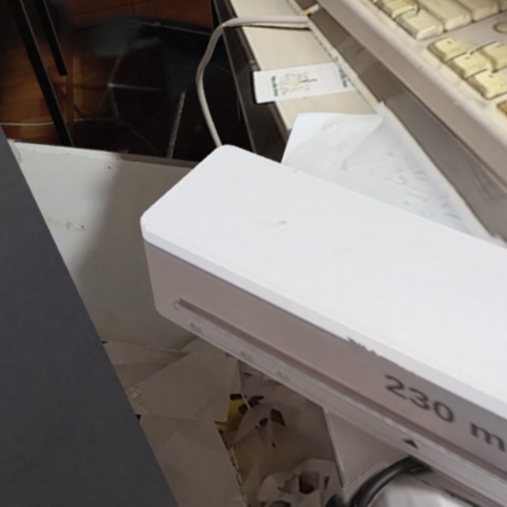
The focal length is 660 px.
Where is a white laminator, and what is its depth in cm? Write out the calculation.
Pixel: (299, 253)
Edges: (334, 413), (410, 212)
Size in the image = √((410 − 334)² + (413 − 212)²) = 215 px
Physical size ≈ 9.3 cm
Depth = focal length × physical size / size in the image = 660 × 9.3 / 215 = 28.5 cm
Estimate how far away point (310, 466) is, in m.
0.981
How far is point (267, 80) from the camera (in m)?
0.464
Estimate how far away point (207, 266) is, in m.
0.278
